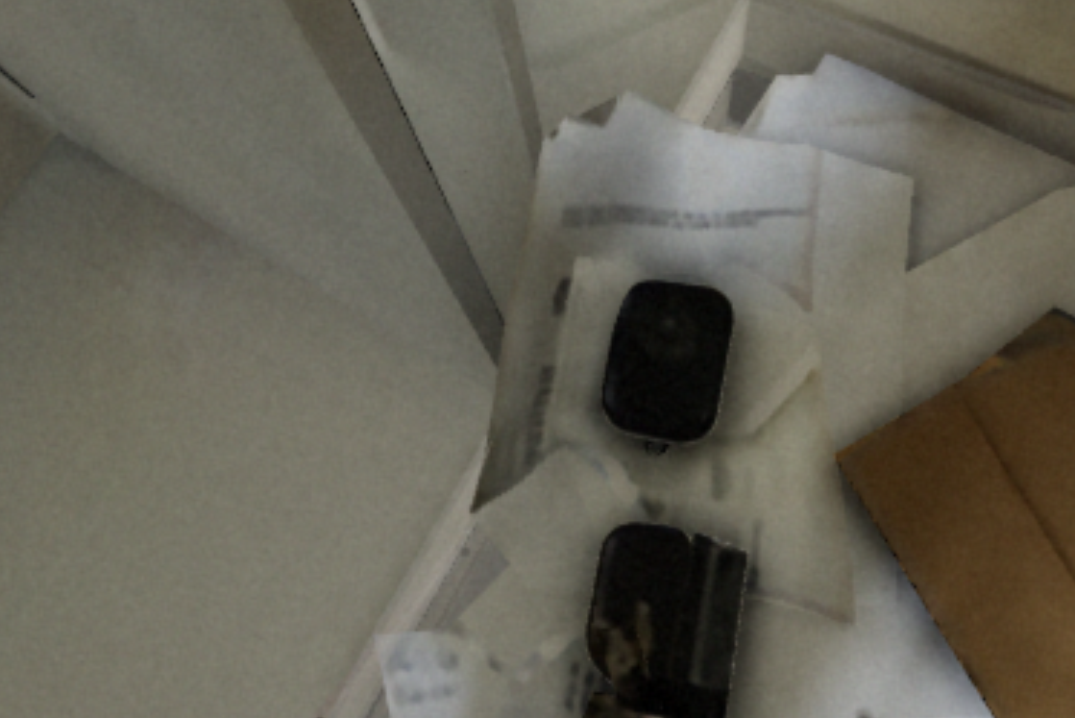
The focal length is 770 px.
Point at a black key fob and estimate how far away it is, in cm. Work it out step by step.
Position in the image: (681, 330)
Edges: (649, 458), (681, 283)
Apparent span = sqrt((681 - 649)**2 + (458 - 283)**2) = 178 px
Physical span ~ 6.0 cm
Depth = focal length * physical span / apparent span = 770 * 6.0 / 178 = 26.0 cm
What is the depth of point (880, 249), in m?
0.269
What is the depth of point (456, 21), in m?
0.372
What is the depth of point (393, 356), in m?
1.127
